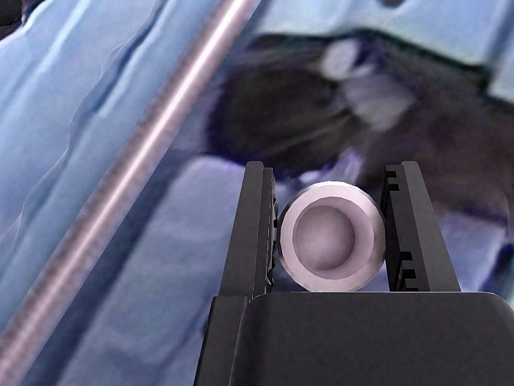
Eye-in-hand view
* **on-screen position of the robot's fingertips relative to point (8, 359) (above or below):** above
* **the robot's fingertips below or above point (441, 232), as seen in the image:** above
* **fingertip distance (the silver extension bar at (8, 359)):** 0.15 metres
